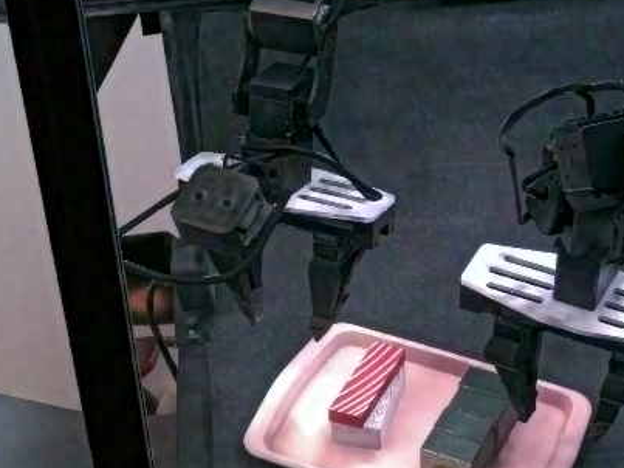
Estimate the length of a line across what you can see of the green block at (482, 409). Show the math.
Actual span: about 4.9 cm
Edge pixels: (464, 389), (509, 438)
Span in the image = sqrt((509 - 464)^2 + (438 - 389)^2) = 67 px
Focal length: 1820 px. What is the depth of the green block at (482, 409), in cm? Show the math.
Distance = focal length * actual span / span in the image = 1820 * 4.9 / 67 = 133.1 cm
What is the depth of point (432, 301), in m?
1.406
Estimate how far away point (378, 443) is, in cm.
128.4
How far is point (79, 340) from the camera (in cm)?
59.9
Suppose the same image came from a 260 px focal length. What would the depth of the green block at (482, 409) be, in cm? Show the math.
Distance = focal length * actual span / span in the image = 260 * 4.9 / 67 = 19.0 cm
